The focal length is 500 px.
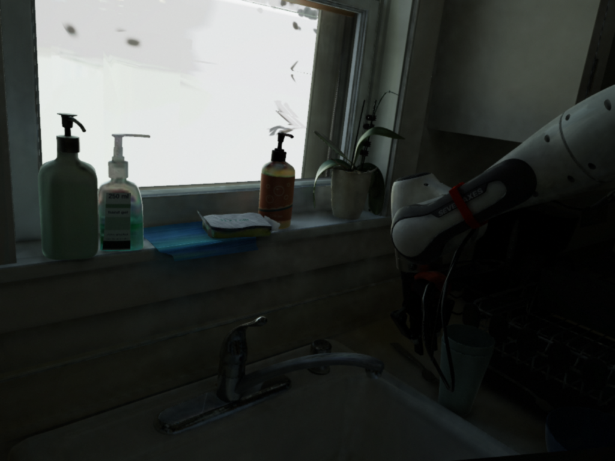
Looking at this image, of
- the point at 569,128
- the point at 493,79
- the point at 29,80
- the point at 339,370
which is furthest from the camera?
the point at 493,79

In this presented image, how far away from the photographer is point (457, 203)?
28.59 inches

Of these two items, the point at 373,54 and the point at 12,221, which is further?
the point at 373,54

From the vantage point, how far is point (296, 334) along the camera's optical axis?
1.091m

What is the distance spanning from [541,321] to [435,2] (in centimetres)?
80.6

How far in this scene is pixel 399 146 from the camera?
112.7 cm

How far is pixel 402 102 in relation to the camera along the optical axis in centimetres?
109.5

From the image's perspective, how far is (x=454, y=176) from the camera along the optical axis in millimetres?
1342

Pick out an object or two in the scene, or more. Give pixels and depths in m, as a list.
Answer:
- potted plant [359,179]: 1.060 m
- large green pump bottle [60,214]: 0.678 m
- faucet [212,404]: 0.816 m
- sponge [217,230]: 0.862 m
- dish rack [596,371]: 0.840 m

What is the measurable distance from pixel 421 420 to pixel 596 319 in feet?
1.797

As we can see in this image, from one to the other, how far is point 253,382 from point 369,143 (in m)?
0.549

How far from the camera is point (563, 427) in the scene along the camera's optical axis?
833 mm

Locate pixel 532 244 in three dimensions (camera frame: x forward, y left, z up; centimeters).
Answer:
(128.0, -57.2, -3.6)

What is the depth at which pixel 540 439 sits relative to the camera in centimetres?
85.5

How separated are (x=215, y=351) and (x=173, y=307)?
0.134m

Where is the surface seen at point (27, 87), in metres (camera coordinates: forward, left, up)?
(0.711, 0.396, 0.201)

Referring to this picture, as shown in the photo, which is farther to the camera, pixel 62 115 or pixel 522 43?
pixel 522 43

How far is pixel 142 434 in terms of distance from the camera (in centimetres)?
75.3
